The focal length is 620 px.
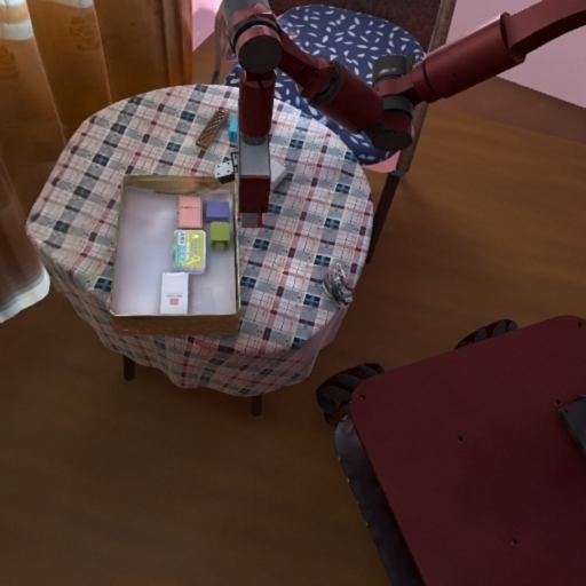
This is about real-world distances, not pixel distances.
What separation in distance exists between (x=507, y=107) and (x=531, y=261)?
2.257 ft

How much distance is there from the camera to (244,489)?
1398 mm

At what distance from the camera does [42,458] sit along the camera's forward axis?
138.7cm

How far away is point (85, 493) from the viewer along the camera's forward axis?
135.6 cm

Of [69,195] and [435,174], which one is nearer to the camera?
[69,195]

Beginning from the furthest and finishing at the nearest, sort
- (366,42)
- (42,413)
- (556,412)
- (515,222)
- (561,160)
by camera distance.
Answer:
(561,160) → (515,222) → (366,42) → (42,413) → (556,412)

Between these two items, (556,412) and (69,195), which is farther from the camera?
(556,412)

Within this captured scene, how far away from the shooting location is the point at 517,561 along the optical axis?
3.460ft

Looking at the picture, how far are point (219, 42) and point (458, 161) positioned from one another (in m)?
0.967

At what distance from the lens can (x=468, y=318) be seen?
1711 millimetres

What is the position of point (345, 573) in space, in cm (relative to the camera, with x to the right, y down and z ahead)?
(11.2, 60.4, 132.5)

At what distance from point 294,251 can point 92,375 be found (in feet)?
2.301

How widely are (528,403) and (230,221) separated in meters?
0.683

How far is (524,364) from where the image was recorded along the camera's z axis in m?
1.265

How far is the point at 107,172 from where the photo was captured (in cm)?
113.5

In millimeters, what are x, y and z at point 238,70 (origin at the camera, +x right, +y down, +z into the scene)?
(-126, -516, 1428)

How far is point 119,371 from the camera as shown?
1.518 metres
